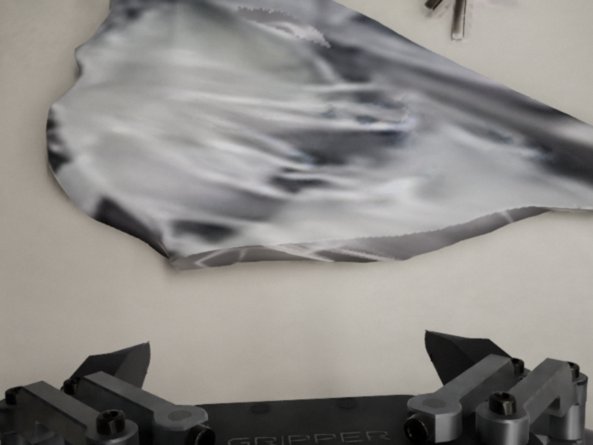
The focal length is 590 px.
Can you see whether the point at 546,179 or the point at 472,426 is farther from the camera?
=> The farther one is the point at 546,179.
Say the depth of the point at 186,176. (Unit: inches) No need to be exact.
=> It's about 14in away.
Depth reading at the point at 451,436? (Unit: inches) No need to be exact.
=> I'd say 5in.
